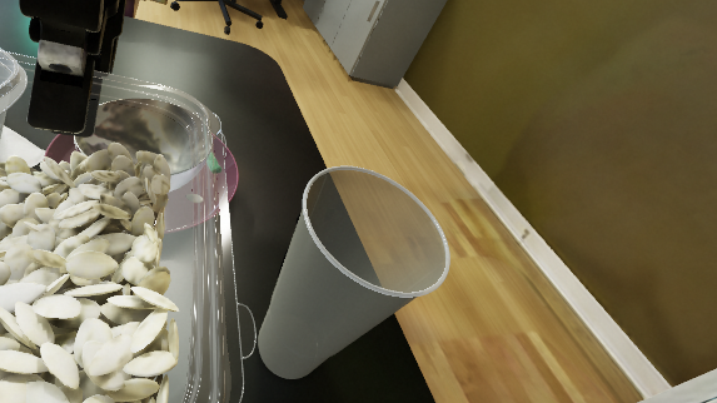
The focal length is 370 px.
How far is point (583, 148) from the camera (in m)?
1.677
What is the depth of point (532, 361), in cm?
133.4
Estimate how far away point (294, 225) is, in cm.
43.2
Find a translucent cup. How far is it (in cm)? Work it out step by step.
Location: (389, 237)
Endpoints: (270, 302), (421, 201)
Size in the image = sqrt((421 - 270)^2 + (302 - 201)^2) = 182 px
Physical size ≈ 13.2 cm
Distance = focal length * physical size / size in the image = 370 * 13.2 / 182 = 26.8 cm
